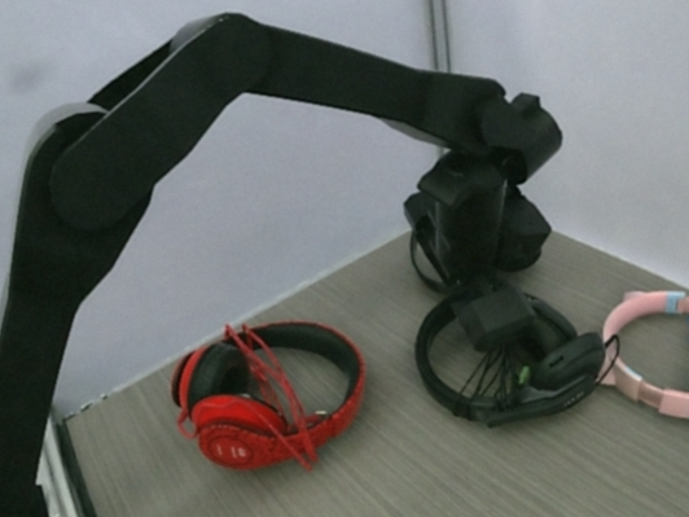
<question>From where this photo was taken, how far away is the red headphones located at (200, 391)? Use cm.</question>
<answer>About 40.4 centimetres.</answer>
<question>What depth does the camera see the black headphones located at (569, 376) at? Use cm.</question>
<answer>Approximately 38.5 centimetres.</answer>
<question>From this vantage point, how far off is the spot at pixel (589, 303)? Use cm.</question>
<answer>About 53.1 centimetres.</answer>
